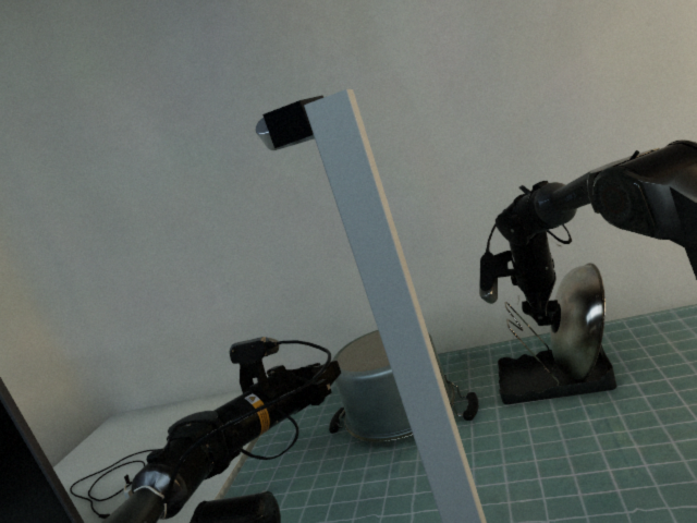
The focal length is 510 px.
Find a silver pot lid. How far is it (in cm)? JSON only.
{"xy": [583, 336], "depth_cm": 83.2}
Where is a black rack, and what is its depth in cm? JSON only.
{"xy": [547, 381], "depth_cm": 95.4}
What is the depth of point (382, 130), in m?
1.092
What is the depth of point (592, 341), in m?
0.824
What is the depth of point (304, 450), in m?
1.005
